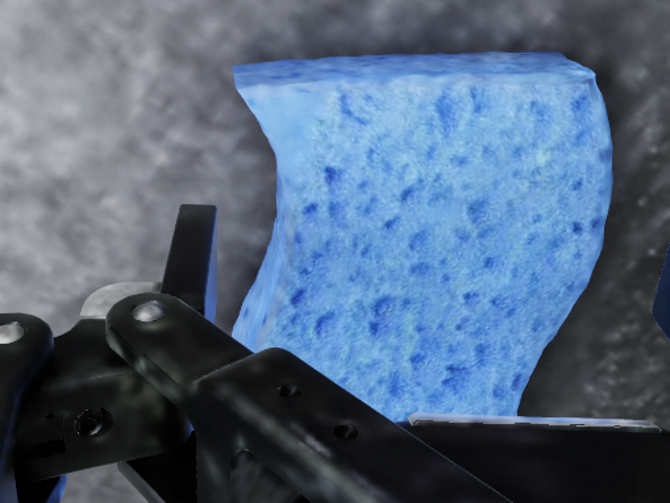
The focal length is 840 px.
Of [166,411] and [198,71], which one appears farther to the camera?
[198,71]

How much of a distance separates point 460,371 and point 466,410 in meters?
0.011

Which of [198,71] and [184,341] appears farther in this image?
[198,71]

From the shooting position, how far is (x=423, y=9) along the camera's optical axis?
17.9cm

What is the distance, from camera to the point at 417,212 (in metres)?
0.173

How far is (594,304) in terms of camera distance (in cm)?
21.4

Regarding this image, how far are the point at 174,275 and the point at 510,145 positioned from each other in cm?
7.5

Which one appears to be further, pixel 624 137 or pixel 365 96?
pixel 624 137

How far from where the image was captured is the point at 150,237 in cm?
20.0

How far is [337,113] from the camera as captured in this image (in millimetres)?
162

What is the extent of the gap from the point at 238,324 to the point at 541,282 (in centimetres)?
7.3

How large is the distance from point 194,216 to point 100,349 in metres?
0.040

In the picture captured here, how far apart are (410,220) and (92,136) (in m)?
0.075

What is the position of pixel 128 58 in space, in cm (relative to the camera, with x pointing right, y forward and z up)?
(-4.5, 18.0, 4.2)

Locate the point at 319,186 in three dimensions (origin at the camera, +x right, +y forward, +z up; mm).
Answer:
(-3, 169, 13)

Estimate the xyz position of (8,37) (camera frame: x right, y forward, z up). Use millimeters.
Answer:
(-71, 176, 47)

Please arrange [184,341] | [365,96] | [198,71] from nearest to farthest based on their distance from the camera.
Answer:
[184,341], [365,96], [198,71]

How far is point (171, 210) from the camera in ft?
0.645

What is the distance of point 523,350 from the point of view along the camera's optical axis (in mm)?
189

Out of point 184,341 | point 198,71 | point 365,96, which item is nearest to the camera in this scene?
point 184,341

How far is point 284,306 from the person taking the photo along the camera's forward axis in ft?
0.590

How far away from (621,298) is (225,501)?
14.2 cm

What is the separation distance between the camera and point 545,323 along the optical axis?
18.6cm
